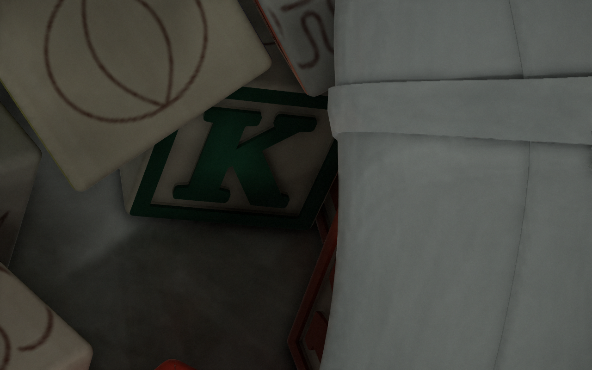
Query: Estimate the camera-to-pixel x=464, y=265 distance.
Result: 14.8 centimeters
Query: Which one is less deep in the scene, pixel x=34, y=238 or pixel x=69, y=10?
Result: pixel x=69, y=10
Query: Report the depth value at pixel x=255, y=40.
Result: 22.5 centimeters
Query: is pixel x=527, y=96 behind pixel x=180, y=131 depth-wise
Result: no
